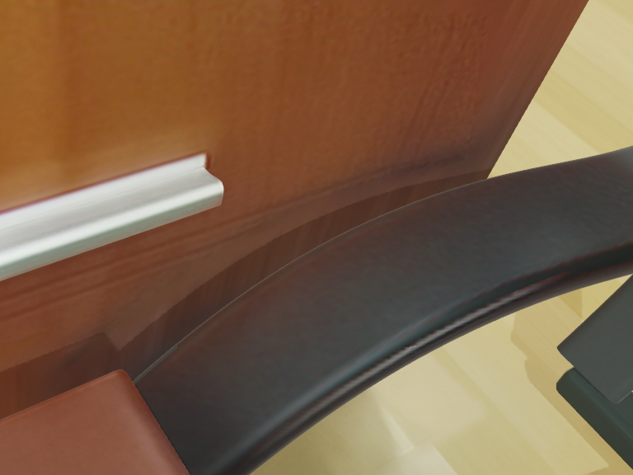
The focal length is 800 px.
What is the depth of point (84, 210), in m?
0.262
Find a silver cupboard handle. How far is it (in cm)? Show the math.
Location: (82, 226)
Edges: (57, 211), (72, 256)
Size in the image = sqrt((72 - 57)^2 + (256 - 211)^2) = 47 px
True size: about 1.6 cm
Depth = focal length * true size / size in the image = 800 * 1.6 / 47 = 27.2 cm
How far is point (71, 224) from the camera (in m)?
0.255
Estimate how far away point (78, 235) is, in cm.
25.3
